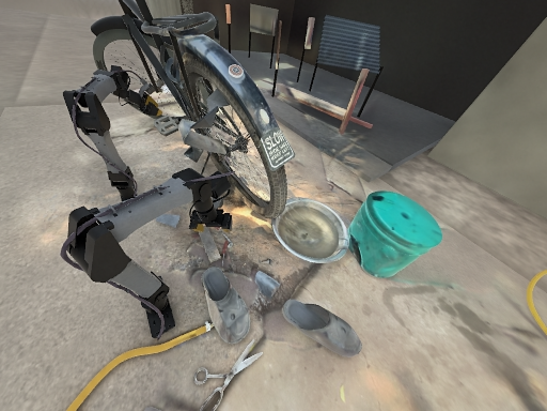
[INFO] lens-to-grey sandal at 339,343 distance: 23.4 inches
[INFO] lens-to-green plastic drum at 390,240 distance: 28.1 inches
[INFO] lens-to-yellow hose at 118,359 distance: 21.2 inches
[INFO] lens-to-black bicycle at 191,67 distance: 22.8 inches
